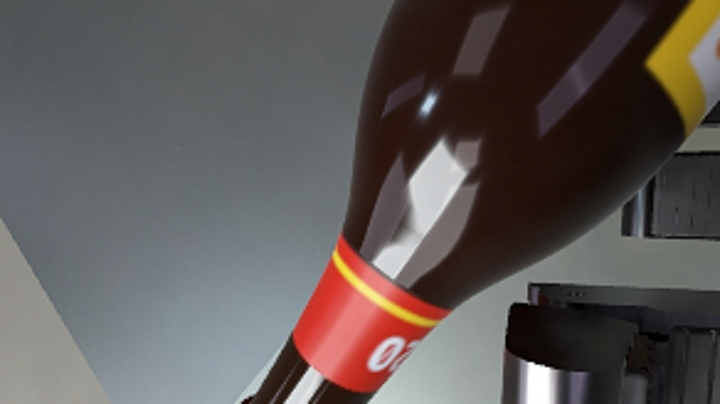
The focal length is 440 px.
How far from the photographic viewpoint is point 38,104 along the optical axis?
0.663 metres

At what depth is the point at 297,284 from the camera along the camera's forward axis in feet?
1.339

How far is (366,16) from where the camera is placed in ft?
1.511

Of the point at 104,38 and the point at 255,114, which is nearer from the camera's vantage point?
the point at 255,114

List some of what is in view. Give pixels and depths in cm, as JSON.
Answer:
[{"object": "small dark sauce bottle", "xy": [506, 6], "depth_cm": 7.1}]

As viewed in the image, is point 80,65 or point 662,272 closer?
point 662,272

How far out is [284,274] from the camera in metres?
0.417

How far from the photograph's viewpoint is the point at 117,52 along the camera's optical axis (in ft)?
2.032

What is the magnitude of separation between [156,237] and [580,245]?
423 millimetres

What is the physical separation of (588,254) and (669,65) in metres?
0.274

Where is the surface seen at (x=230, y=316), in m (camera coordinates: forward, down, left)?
(0.431, 0.112, 0.118)

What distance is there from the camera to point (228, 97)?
0.513 m

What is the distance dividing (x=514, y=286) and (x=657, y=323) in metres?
0.281

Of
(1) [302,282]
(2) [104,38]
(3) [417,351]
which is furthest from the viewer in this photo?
(2) [104,38]

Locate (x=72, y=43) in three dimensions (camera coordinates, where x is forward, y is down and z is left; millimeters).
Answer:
(667, -202, 368)

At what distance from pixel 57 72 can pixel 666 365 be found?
767mm

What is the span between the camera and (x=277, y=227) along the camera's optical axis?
1.430 ft

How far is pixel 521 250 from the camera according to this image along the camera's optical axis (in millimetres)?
85
